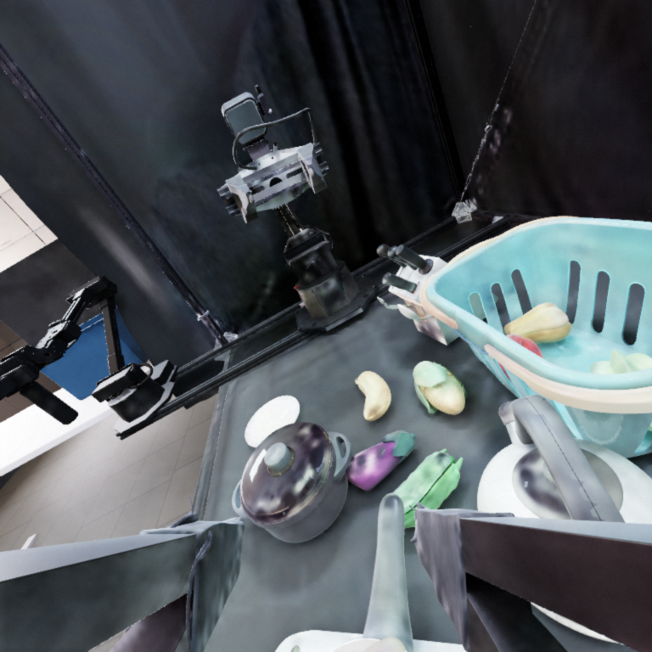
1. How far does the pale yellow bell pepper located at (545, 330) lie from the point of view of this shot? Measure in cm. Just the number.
35.8
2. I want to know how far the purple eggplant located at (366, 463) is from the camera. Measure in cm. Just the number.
32.8
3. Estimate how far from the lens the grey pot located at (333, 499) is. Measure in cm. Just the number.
31.5
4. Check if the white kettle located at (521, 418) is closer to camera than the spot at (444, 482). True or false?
True
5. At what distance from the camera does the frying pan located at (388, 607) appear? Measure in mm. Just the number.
199
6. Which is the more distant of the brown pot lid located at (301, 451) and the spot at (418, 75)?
spot at (418, 75)
